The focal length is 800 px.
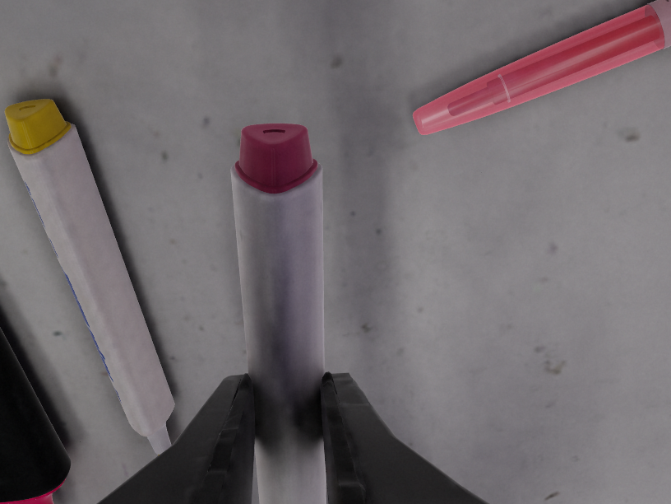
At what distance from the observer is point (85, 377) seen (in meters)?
0.218

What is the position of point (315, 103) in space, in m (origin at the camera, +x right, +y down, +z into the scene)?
(-0.004, -0.033, 0.177)

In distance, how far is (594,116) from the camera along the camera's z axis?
0.605ft

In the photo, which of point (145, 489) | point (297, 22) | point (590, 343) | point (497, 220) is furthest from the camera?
point (590, 343)

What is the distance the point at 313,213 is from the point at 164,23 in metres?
0.064

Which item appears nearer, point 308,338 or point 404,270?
point 308,338

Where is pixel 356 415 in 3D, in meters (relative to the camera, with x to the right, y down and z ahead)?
(0.003, 0.024, 0.118)

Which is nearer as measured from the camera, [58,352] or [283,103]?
[283,103]

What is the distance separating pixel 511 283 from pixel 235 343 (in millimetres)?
76

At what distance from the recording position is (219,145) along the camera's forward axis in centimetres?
18.1

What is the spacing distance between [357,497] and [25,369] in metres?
0.152

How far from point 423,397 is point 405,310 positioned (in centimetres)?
3.4

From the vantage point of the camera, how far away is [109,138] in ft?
0.585

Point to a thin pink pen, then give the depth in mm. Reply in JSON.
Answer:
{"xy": [653, 24], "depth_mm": 163}

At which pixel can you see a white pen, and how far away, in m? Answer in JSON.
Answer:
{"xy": [285, 473], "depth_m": 0.145}

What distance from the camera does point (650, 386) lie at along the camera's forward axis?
0.785 feet

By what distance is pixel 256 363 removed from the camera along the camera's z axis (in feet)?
0.451

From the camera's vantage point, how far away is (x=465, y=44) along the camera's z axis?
0.172 metres

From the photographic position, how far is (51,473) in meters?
0.216
